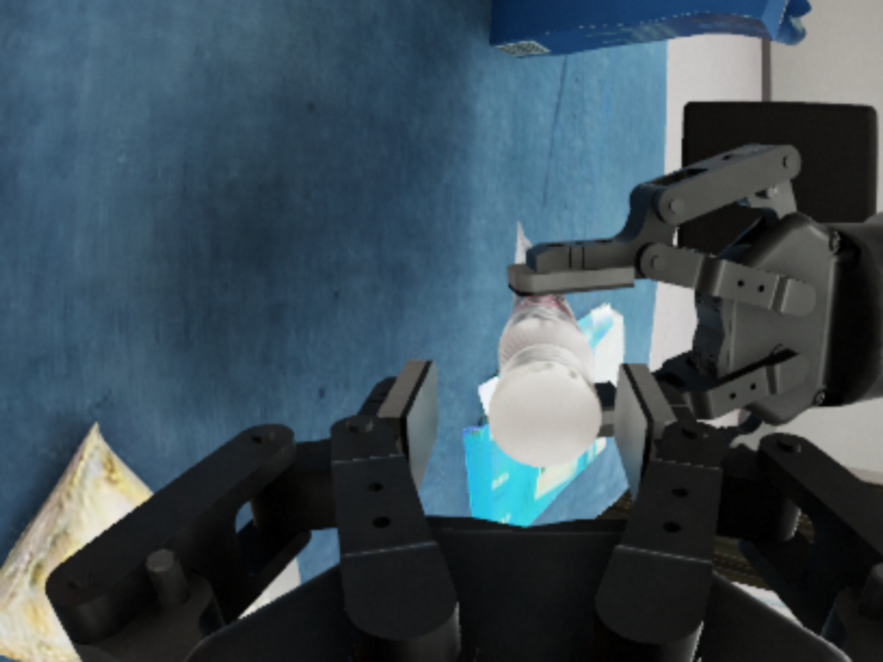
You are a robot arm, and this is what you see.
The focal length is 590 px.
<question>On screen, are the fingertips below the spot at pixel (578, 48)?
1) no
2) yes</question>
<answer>2)</answer>
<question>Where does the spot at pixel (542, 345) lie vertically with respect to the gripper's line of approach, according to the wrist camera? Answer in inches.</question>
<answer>Up 0.5 inches.</answer>
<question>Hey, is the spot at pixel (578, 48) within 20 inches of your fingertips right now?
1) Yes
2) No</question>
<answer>1)</answer>
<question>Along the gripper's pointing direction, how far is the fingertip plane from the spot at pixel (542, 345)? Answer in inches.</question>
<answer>0.4 inches.</answer>
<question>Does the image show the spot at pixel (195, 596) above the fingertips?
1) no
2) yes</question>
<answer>1)</answer>
